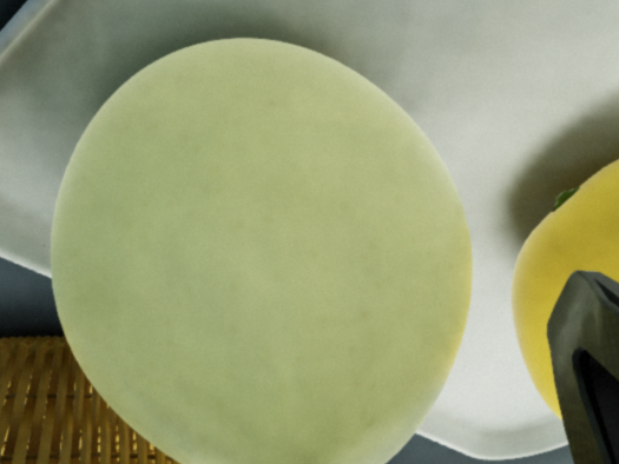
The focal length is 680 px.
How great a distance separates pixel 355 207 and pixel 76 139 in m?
0.080

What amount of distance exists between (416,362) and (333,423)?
0.048 feet

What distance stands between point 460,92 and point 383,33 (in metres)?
0.027

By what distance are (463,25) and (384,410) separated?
0.290ft

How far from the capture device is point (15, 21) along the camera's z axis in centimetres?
10.7

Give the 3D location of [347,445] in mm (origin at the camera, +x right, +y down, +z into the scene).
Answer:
(4, 26, 85)

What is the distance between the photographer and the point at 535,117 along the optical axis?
0.559 ft

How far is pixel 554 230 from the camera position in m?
0.164

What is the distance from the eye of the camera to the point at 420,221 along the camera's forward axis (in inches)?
3.74

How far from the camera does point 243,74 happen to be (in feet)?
0.330

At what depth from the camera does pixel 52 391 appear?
191 mm

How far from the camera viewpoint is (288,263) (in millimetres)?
84

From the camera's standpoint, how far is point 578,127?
177mm

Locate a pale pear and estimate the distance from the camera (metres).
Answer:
[226,200], 0.086 metres

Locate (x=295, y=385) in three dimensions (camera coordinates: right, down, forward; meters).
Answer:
(-0.002, 0.018, 0.082)
